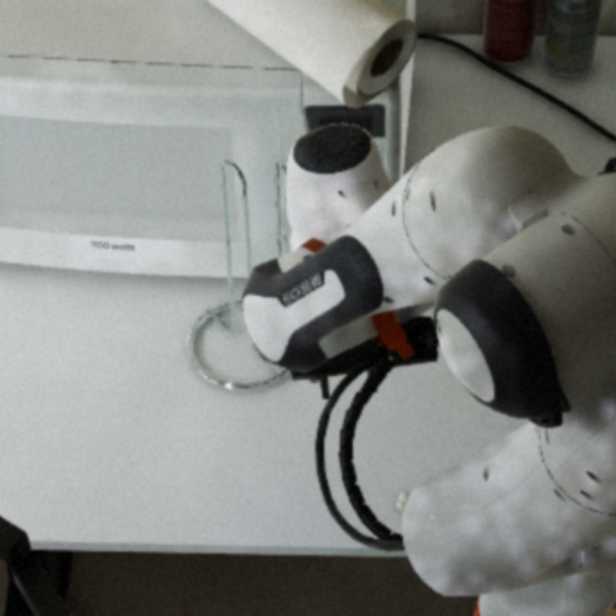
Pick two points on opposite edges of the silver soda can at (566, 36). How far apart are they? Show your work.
Real size ≈ 6.4 cm
Edge pixels: (546, 34), (597, 39)
Size in the image = √((597 − 546)² + (39 − 34)²) = 51 px
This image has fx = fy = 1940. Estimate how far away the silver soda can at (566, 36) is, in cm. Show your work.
Distance from the camera = focal length × real size / size in the image = 1940 × 6.4 / 51 = 243.5 cm
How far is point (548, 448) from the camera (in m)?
1.365
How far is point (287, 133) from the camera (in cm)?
204.5
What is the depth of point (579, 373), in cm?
125.6
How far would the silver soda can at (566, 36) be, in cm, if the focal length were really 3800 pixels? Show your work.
Distance from the camera = focal length × real size / size in the image = 3800 × 6.4 / 51 = 476.9 cm
